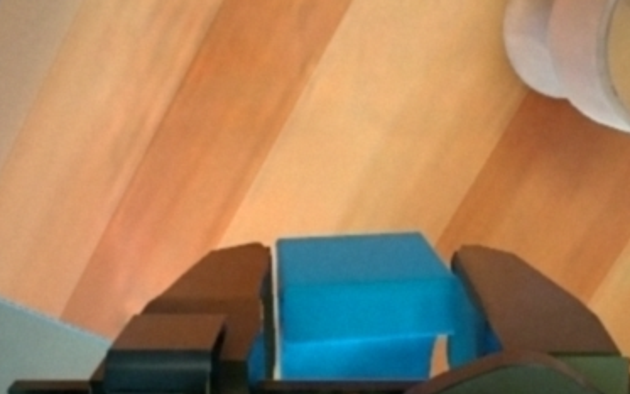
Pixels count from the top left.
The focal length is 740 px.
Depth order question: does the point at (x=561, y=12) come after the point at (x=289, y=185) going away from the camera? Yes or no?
no
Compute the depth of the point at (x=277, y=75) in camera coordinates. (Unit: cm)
20.6 cm
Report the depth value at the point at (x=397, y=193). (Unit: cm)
22.1 cm
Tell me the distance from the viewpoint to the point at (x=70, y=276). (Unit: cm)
21.3 cm
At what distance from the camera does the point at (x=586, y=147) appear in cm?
22.7 cm
